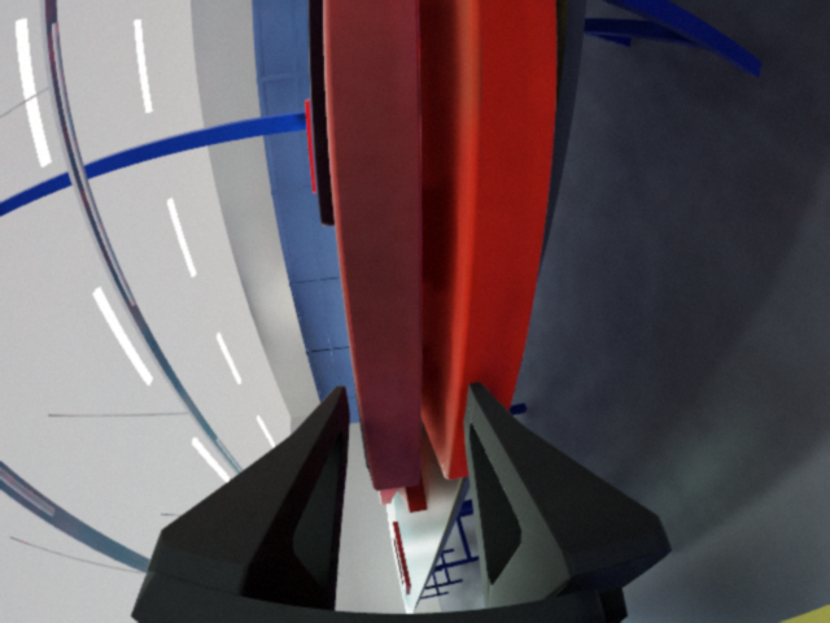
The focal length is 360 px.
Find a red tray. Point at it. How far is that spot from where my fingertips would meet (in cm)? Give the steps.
Where the fingertips would meet: at (405, 395), depth: about 11.6 cm
Red tray: at (367, 158), depth: about 7.3 cm
Forward = object depth - fingertip depth = 7.3 - 11.6 = -4.3 cm
Right of the fingertips: about -0.7 cm
Down from the fingertips: about -6.0 cm
Straight-line distance = sqrt(forward^2 + right^2 + down^2) = sqrt((-4.3)^2 + (-0.7)^2 + (-6.0)^2) = 7.4 cm
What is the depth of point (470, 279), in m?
0.087
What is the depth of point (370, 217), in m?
0.080
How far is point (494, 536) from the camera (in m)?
0.084
